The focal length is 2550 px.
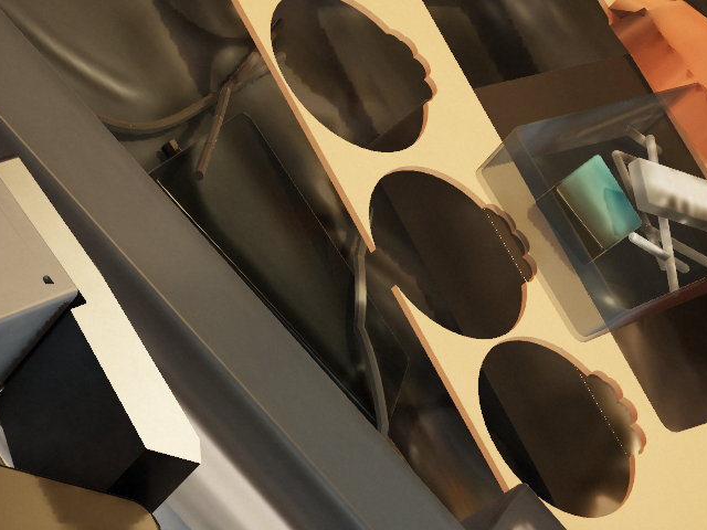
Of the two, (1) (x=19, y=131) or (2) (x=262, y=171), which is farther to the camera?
(2) (x=262, y=171)

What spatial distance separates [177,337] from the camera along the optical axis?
757mm

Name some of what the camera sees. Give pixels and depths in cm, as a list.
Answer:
- brown cable [200, 163]: 82.9 cm

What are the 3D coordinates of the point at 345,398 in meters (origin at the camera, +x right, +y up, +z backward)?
(-0.003, -0.041, -0.792)

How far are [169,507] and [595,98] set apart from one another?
323mm

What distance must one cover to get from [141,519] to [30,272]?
1.39 inches

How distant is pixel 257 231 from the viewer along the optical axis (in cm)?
89.0

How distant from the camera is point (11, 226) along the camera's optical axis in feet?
1.096

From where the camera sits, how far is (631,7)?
1.069 m

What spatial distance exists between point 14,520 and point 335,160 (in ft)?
1.962

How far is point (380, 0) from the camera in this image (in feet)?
3.214

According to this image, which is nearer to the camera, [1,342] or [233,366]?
[1,342]

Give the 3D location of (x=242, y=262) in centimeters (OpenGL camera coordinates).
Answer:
(-3.8, 0.1, -87.5)

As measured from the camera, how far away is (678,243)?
1.005 m

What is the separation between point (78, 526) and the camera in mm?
325

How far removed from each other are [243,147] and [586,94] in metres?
0.185

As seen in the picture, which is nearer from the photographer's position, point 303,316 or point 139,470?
point 139,470

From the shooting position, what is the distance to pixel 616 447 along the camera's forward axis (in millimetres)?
932
